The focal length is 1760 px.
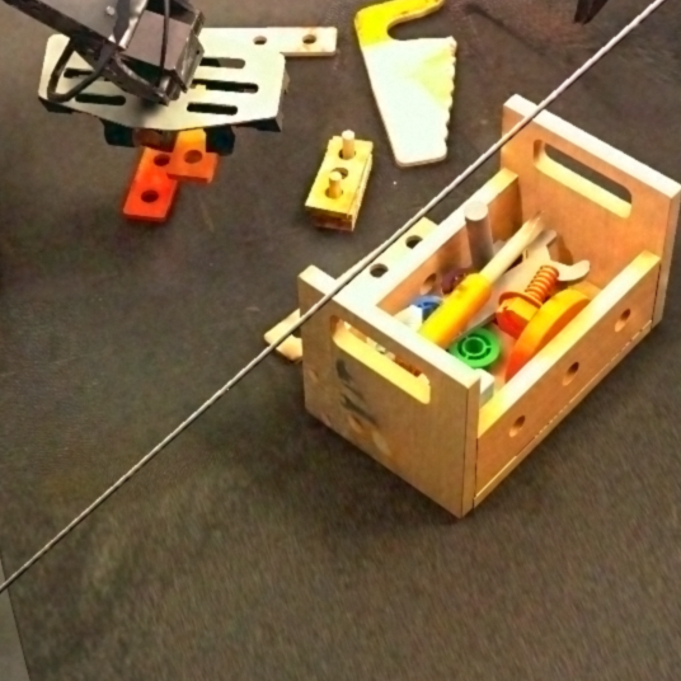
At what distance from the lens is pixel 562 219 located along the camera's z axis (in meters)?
1.13

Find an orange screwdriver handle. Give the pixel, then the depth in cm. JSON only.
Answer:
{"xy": [475, 291], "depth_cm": 107.4}

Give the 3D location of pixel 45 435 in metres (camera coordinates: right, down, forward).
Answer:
(-0.186, 0.060, 1.106)

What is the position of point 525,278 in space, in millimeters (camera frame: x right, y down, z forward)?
(116, -39, 1104)

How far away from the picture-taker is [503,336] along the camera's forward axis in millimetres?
1101

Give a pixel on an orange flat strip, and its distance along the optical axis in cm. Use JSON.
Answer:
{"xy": [144, 184], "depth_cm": 123.7}

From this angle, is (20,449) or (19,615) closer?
(19,615)

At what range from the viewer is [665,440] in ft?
3.57

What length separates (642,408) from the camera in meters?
1.10

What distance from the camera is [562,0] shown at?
1356 millimetres

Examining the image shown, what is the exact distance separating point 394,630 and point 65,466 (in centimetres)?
23.4

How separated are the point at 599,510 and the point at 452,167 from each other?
30.2 cm

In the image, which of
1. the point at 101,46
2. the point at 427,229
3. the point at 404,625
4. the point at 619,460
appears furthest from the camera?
the point at 427,229

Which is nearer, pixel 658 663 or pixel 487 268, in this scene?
pixel 658 663

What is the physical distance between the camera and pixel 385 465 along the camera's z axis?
1080 millimetres

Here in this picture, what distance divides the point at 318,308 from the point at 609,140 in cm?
68.1

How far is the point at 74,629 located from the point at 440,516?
0.741 feet

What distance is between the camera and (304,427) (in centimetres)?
110.4

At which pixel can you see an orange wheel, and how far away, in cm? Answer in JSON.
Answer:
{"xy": [574, 300], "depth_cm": 105.3}

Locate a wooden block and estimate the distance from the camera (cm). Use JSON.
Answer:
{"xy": [318, 201], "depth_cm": 119.9}

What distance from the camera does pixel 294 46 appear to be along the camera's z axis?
1.32 m
